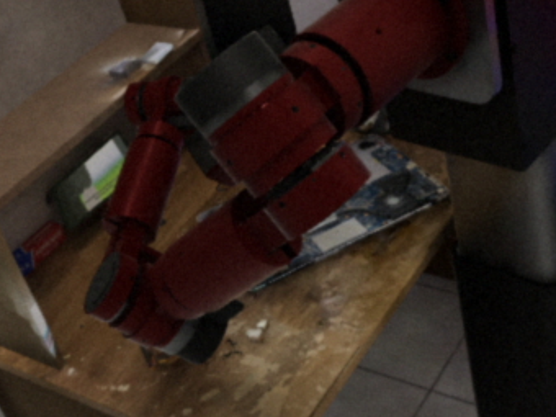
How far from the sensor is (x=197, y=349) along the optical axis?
109.3 centimetres

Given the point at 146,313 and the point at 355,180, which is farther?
the point at 146,313

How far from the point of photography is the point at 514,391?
145.5cm

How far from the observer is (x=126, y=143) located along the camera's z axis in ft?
5.59

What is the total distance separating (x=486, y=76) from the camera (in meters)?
0.99

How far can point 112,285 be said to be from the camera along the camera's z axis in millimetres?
1041

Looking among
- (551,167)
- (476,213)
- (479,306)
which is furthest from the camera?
(479,306)

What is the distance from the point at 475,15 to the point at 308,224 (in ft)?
0.91

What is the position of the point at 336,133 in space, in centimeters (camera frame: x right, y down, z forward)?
(5.4, -7.1, 91.5)

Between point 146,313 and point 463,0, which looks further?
point 146,313

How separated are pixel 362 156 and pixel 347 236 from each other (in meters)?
0.21

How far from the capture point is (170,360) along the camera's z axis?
52.08 inches

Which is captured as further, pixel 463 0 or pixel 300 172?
pixel 463 0

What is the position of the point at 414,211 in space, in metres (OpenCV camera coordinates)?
(0.202, 0.005, 1.451)

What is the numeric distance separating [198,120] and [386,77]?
0.607ft

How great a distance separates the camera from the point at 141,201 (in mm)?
1101

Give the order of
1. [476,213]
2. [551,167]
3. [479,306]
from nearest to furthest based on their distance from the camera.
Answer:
[551,167]
[476,213]
[479,306]

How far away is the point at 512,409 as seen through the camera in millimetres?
1485

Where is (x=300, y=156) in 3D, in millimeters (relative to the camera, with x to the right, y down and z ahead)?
(19, -45, 846)

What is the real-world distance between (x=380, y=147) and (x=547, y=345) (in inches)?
17.21

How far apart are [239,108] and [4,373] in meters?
0.84

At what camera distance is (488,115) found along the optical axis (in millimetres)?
1073

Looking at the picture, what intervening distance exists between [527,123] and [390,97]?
20.8cm
